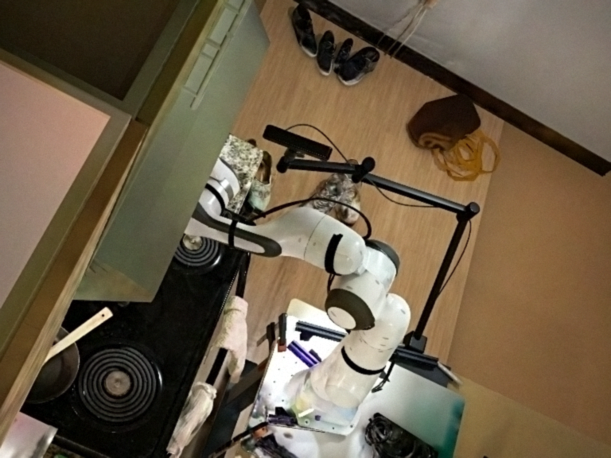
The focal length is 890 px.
The picture puts point 407,374 at a depth of 2.7 m.
Of point 203,342 and point 4,390, the one with the larger depth is point 203,342.
The direct distance between point 4,390 and point 399,417 works out to 1.9 m.
The estimated depth of the stove burner coil at 116,382 from the camera is 2.2 m.
Relative to the camera, point 297,102 sits at a depth of 3.9 m.
As far as I can tell, point 103,419 is 2.1 m from the camera.
The depth of point 399,417 is 2.6 m.
